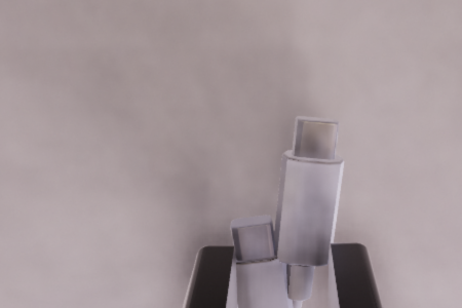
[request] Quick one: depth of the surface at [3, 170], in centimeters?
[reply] 11.9
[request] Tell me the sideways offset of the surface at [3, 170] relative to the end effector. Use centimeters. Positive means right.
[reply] -5.4
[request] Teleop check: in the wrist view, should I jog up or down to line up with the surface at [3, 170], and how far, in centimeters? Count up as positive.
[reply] 2.0
